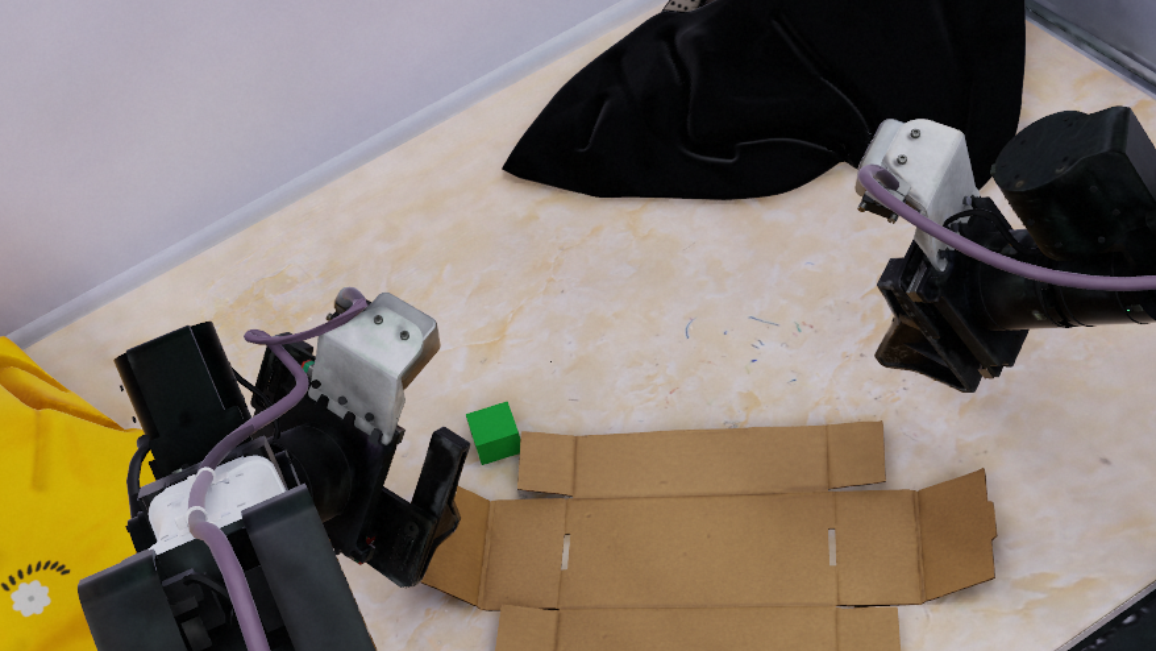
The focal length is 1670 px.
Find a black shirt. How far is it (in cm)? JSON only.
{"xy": [782, 107], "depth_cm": 129.9}
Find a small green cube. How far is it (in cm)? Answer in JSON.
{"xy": [497, 442], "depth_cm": 117.0}
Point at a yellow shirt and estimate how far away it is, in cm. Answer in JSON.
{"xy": [0, 489], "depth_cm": 115.1}
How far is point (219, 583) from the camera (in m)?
0.60
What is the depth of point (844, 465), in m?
1.12
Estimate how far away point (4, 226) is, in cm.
131.7
